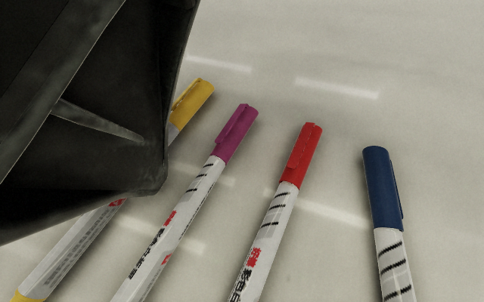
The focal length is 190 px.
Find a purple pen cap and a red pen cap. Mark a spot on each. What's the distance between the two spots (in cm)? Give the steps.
Purple pen cap: at (234, 131), depth: about 10.6 cm
Red pen cap: at (297, 163), depth: about 9.2 cm
Offset in the image plane: about 3.6 cm
Depth offset = 10.6 - 9.2 = 1.4 cm
Total distance = sqrt(offset in the image plane^2 + depth offset^2) = sqrt(3.6^2 + 1.4^2) = 3.9 cm
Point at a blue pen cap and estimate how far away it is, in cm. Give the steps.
Location: (380, 169)
Edge pixels: (376, 145), (389, 227)
Apparent size = sqrt((389 - 376)^2 + (227 - 145)^2) = 83 px
Real size: about 4.1 cm
Distance from the camera = focal length * real size / apparent size = 190 * 4.1 / 83 = 9.4 cm
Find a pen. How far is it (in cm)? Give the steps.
Location: (252, 265)
Edge pixels: (254, 240), (276, 250)
Apparent size = sqrt((276 - 254)^2 + (250 - 240)^2) = 24 px
Real size: about 1.0 cm
Distance from the camera = focal length * real size / apparent size = 190 * 1.0 / 24 = 7.9 cm
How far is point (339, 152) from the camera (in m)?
0.11
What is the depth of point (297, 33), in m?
0.17
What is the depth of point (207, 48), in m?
0.17
